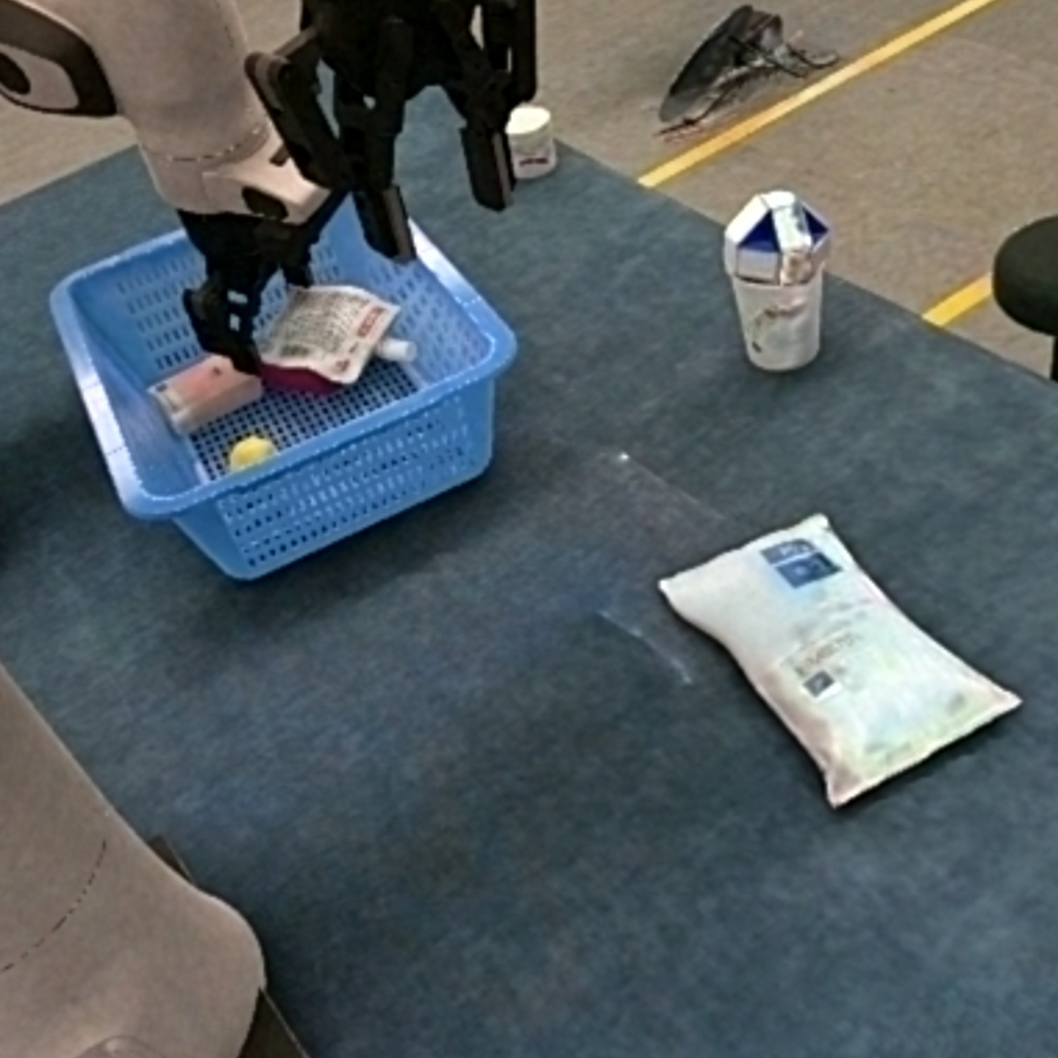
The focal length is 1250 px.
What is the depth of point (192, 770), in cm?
73.9
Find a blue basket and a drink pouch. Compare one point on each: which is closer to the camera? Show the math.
Blue basket: pixel (137, 467), depth ≈ 78.4 cm
Drink pouch: pixel (292, 351), depth ≈ 97.5 cm
Comparison: 78.4 < 97.5
Answer: blue basket
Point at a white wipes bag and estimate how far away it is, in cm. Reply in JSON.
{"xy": [842, 631], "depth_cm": 70.8}
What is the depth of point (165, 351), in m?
1.022
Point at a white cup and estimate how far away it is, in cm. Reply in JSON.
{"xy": [776, 345], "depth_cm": 91.1}
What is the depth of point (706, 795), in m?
0.672
